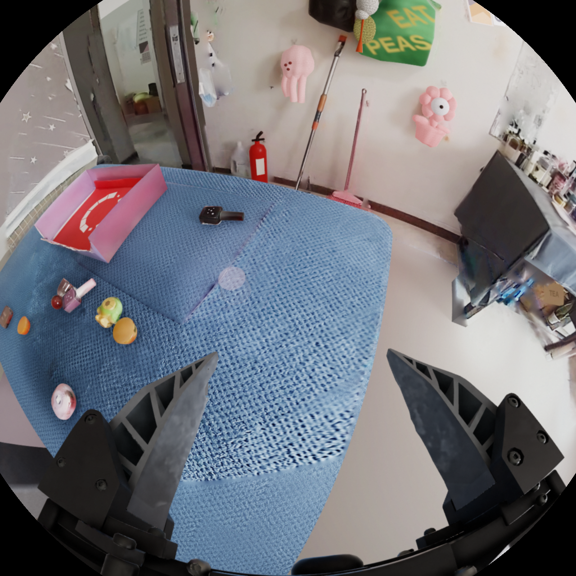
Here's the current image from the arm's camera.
Of the black nail polish bottle at 209,215 and the clear cylinder at 233,284, is the latter farther from the camera? Yes or no?
no
Of the spot at pixel 100,249 and the pink rounded block at 66,402, is the latter farther from the camera? Yes or no?
no
Of the open cardboard box at 132,201 and the spot at pixel 446,422, is the latter farther from the camera? Yes or no?
no
Of the spot at pixel 127,449 and the purple nail polish bottle at 75,298, is the latter farther from the camera? Yes or no?
yes
